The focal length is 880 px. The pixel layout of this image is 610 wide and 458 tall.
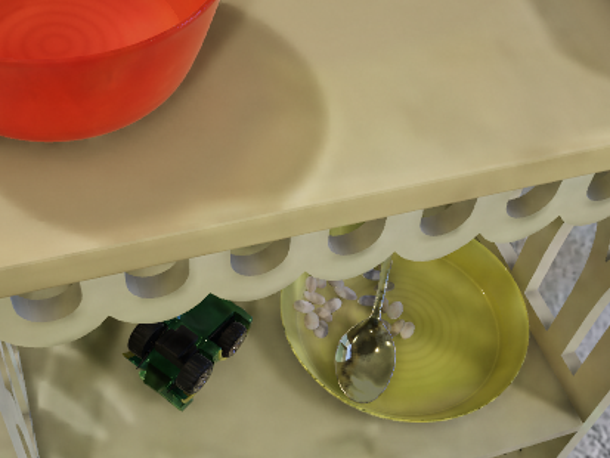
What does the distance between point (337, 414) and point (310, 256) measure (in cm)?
29.0

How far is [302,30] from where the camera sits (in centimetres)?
33.0

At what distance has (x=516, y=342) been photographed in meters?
0.644

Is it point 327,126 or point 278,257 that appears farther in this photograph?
point 278,257

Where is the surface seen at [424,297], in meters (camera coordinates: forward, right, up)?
(0.673, 0.092, -0.053)

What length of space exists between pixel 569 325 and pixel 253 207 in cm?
40.7

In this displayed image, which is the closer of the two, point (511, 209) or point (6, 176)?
point (6, 176)

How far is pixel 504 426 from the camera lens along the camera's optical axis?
614 millimetres

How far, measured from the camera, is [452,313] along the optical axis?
0.667 m

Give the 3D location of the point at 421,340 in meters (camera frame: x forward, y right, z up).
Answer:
(0.647, 0.086, -0.083)

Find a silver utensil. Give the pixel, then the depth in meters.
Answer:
(375, 364), 0.627 meters

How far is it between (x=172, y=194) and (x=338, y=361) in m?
0.368

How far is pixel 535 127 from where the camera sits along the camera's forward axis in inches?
12.19

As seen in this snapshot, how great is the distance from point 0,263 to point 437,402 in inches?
16.71

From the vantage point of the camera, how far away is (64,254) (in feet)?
0.837

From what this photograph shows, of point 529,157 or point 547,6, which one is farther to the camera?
point 547,6

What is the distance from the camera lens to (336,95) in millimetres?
309

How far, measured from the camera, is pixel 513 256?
69.0 centimetres
